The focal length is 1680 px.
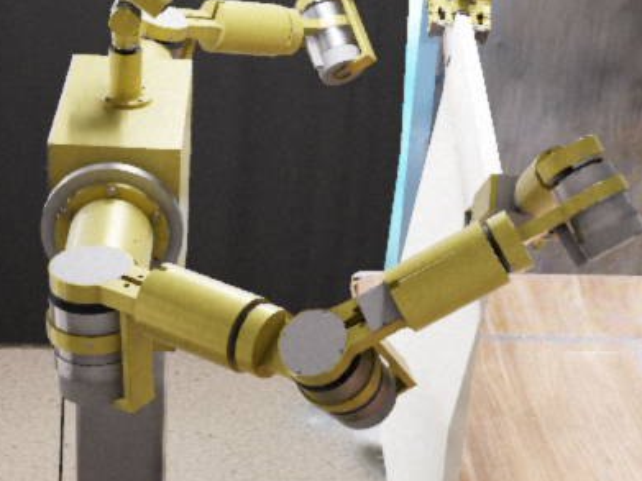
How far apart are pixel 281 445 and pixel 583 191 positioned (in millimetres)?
2611

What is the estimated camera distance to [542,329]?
293.7 centimetres

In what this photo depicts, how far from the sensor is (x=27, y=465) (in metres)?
3.94

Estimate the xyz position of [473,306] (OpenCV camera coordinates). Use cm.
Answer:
(18.0, 7.8, 200.0)

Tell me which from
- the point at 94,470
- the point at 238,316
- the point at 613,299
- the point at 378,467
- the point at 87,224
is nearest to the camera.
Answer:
the point at 238,316

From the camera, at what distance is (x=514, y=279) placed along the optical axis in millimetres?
3088

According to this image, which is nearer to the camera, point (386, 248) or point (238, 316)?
point (238, 316)

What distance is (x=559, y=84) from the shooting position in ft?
13.97

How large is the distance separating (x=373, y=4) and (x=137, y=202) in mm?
2114

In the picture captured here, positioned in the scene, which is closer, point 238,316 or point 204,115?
point 238,316

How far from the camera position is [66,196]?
203.5 cm

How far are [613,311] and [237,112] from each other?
1395mm

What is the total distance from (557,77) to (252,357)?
2698 millimetres

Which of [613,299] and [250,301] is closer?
[250,301]

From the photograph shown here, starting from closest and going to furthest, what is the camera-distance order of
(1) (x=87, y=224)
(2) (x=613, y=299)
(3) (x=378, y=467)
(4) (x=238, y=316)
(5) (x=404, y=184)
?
(4) (x=238, y=316) < (1) (x=87, y=224) < (2) (x=613, y=299) < (3) (x=378, y=467) < (5) (x=404, y=184)

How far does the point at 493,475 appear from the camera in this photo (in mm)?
2540

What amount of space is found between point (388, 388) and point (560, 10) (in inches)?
103.49

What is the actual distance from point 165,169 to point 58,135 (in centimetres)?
13.9

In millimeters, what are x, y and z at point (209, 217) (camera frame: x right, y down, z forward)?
(-282, -58, 4254)

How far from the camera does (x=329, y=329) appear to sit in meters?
1.62

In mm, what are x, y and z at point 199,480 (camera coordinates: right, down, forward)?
(-285, 562, 3939)

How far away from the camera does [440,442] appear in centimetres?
208.5

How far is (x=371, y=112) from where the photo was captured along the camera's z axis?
4179 mm
